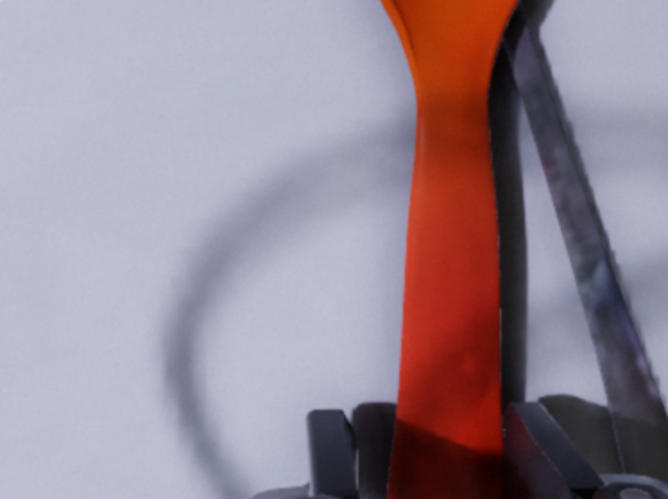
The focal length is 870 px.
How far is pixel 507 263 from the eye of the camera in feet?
0.578

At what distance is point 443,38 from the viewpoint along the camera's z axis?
0.159 m

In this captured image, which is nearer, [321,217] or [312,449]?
[312,449]

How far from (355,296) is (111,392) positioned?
0.175 ft

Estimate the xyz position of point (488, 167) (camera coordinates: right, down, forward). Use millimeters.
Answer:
(28, -15, 161)

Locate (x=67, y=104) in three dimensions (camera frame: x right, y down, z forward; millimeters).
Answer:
(-52, -28, 167)

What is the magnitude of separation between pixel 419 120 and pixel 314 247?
33 mm

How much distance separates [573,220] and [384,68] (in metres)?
0.047

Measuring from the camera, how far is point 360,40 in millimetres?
168

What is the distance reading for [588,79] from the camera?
17.1cm

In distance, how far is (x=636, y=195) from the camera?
0.175 meters

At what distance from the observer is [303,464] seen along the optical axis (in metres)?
0.181

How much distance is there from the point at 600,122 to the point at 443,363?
5.6 centimetres

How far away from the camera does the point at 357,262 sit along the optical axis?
17.4 cm

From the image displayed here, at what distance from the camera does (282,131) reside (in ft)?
0.555

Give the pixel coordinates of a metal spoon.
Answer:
[608,304]
